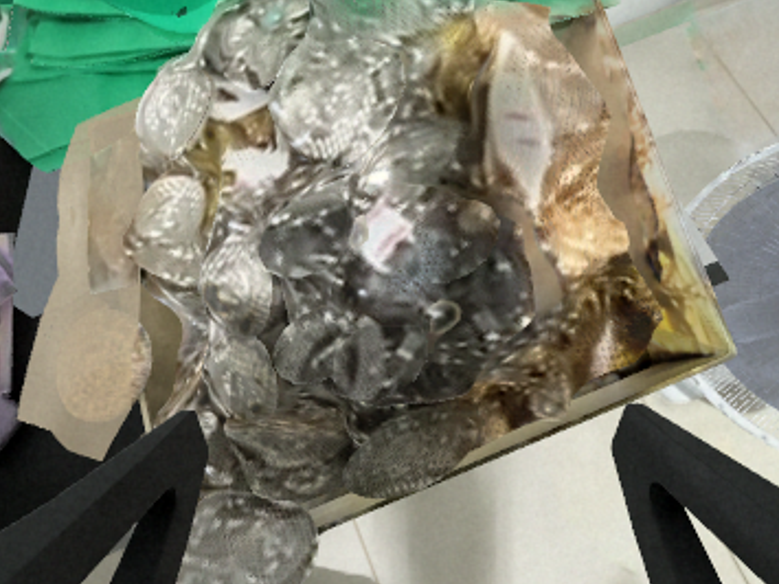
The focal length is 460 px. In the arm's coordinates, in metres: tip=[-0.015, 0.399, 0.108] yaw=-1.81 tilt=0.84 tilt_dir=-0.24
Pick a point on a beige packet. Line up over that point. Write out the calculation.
Beige packet: at (93, 380)
Where the gripper would land: (404, 426)
Error right in the image ≈ -0.109 m
Error up in the image ≈ 0.016 m
Image right, in the arm's axes = (cos(yaw), sin(yaw)) = (cos(-1.81), sin(-1.81)) = (-0.237, -0.972)
Image up, in the arm's axes = (-sin(yaw), cos(yaw)) = (0.972, -0.237)
Move = error right × image right + error up × image up = -0.109 × (-0.237, -0.972) + 0.016 × (0.972, -0.237) = (0.041, 0.102) m
New position = tip + move = (-0.015, 0.399) + (0.041, 0.102) = (0.026, 0.501) m
Length of the move = √(0.041² + 0.102²) = 0.110 m
Already lined up (within 0.02 m)? 0.110 ≥ 0.02, so no
